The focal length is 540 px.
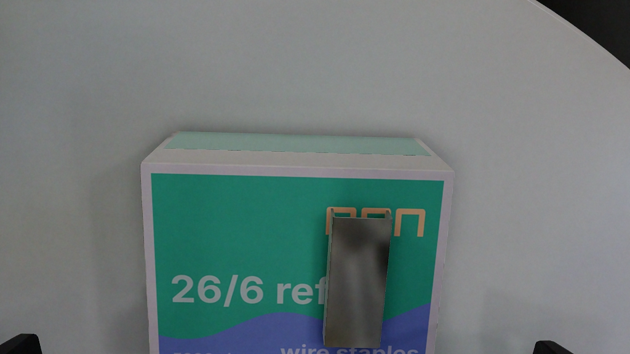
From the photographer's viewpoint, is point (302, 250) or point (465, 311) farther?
point (465, 311)

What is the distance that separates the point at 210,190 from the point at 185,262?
17 mm

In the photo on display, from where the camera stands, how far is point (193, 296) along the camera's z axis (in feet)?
0.39

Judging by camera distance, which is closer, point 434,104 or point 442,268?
point 442,268

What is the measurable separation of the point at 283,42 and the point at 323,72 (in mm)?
13

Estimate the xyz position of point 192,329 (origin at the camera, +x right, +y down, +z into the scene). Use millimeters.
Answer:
(-27, 34, 121)

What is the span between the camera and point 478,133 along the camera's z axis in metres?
0.15

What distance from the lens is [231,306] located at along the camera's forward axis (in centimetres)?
12.0

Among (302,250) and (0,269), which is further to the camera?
(0,269)

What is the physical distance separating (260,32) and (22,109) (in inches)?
2.55

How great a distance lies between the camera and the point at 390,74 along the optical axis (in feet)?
0.46

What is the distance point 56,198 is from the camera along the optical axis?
0.15 meters

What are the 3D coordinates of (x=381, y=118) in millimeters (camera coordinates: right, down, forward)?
(18, -16, 144)

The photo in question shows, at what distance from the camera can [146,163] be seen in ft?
0.36

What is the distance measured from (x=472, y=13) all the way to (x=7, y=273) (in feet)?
0.47

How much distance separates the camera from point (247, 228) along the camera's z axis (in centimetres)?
11.5

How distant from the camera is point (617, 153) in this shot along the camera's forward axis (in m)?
0.15
